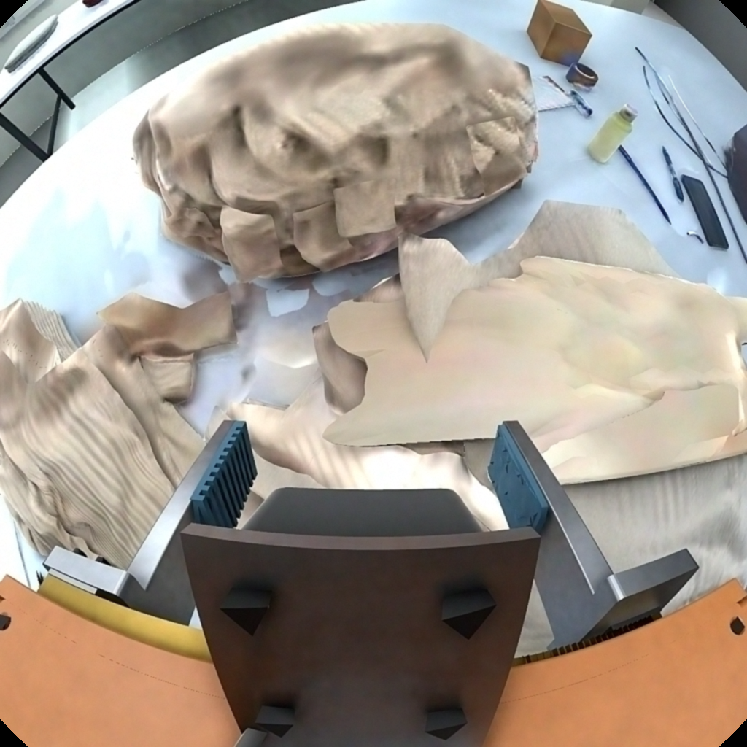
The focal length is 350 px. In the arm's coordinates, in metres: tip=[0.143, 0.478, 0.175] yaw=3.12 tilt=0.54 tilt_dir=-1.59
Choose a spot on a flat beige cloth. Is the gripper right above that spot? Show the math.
Flat beige cloth: at (565, 357)
Going straight down, the gripper lands at: (372, 432)
Offset right in the image ≈ 0.143 m
Offset up in the image ≈ 0.052 m
Image right, in the arm's axes = (cos(yaw), sin(yaw)) = (cos(3.12), sin(3.12)) = (-1.000, 0.022)
Image up, in the arm's axes = (-sin(yaw), cos(yaw)) = (-0.022, -1.000)
Move = offset right × image right + offset up × image up = 0.143 × (-1.000, 0.022) + 0.052 × (-0.022, -1.000) = (-0.144, -0.049) m
Target = tip + move = (0.143, 0.478) + (-0.144, -0.049) = (-0.001, 0.429) m
Length of the move = √((-0.144)² + (-0.049)²) = 0.152 m
Lined up (within 0.02 m)? 0.152 ≥ 0.02, so no
